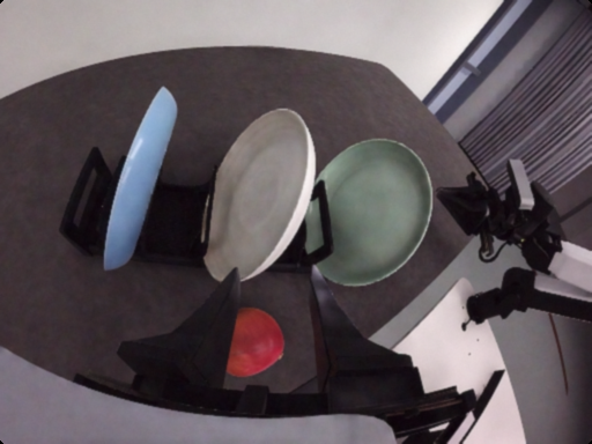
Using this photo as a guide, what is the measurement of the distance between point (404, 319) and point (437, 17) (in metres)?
1.545

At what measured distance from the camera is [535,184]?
0.276 metres

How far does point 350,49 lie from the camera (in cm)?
80.2

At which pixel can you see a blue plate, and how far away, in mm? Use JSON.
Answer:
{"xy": [145, 170], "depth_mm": 157}

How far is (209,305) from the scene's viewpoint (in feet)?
0.367

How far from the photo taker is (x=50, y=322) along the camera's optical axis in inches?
7.61

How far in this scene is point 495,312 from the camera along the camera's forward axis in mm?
386

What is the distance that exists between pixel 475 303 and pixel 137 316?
61.2cm

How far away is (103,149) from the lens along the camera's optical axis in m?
0.325

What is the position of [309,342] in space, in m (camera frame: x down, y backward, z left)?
(0.160, -0.309, -0.018)

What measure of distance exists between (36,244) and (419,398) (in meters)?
0.439

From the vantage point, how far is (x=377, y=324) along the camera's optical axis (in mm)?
355

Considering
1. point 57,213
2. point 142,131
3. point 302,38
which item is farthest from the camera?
point 302,38

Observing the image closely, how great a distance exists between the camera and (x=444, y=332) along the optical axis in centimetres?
39.4

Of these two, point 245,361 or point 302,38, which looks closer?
point 245,361

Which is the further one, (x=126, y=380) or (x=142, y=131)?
(x=126, y=380)

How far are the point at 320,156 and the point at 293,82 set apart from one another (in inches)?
10.26

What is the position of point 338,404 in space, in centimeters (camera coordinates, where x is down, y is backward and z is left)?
(5.7, -6.4, -1.3)
